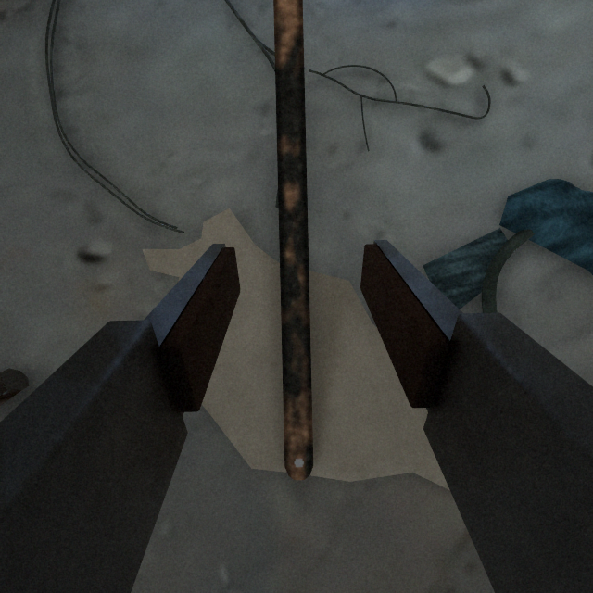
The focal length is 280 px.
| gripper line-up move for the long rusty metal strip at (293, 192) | Left by 0.2 centimetres; up by 1.5 centimetres. |
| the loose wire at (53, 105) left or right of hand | Left. |
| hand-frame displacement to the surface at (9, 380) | Left by 12.2 centimetres; down by 5.4 centimetres; forward by 0.7 centimetres. |
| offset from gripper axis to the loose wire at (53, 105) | Left by 12.7 centimetres; up by 4.9 centimetres. |
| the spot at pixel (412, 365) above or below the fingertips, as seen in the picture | Below. |
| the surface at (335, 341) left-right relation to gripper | Right. |
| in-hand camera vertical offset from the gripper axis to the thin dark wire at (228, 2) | Up by 10.0 centimetres. |
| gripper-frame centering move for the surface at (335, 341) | Right by 1.7 centimetres; down by 4.5 centimetres. |
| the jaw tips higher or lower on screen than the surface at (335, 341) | Higher. |
